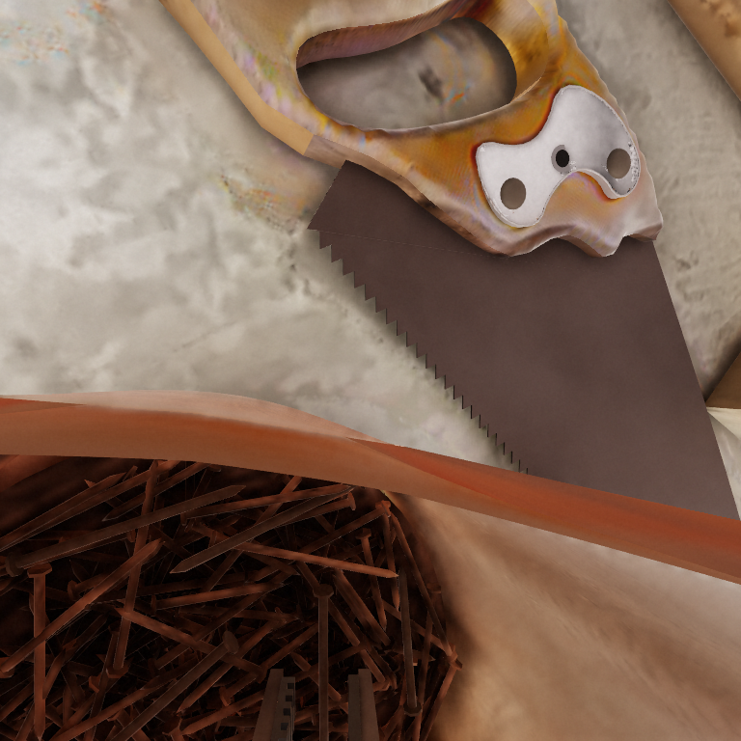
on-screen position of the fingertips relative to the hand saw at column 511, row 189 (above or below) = Below
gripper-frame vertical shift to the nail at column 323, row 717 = Down by 18 mm
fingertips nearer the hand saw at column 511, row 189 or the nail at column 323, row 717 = The nail
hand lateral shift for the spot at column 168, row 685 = Left by 47 mm
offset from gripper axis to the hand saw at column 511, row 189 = Right by 68 mm; up by 154 mm
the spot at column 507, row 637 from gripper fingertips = 61 mm
